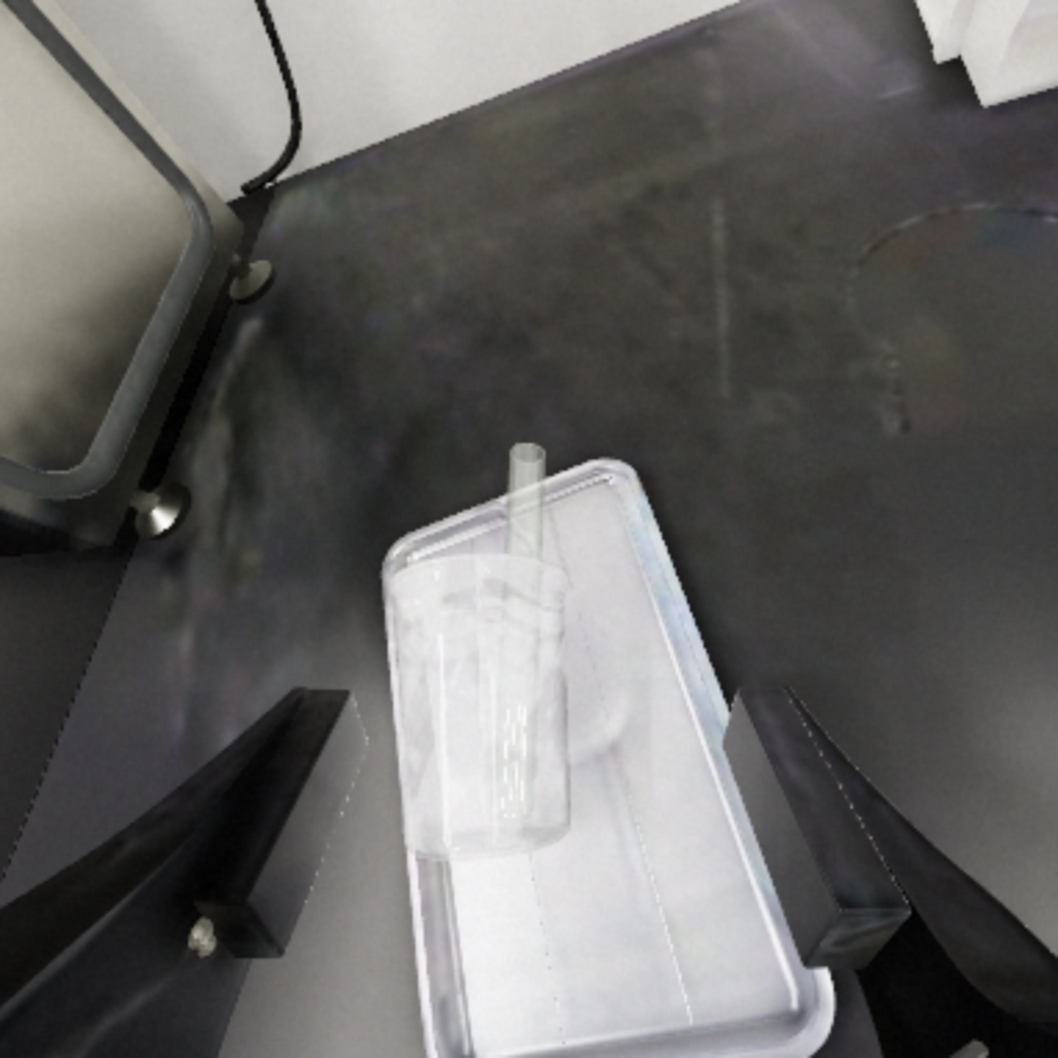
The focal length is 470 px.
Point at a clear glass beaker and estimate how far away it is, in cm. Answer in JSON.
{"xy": [452, 787], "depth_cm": 15.6}
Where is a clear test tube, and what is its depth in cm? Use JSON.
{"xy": [524, 461], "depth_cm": 23.8}
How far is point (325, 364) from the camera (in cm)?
37.1
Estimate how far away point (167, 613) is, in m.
0.327
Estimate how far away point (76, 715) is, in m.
0.319
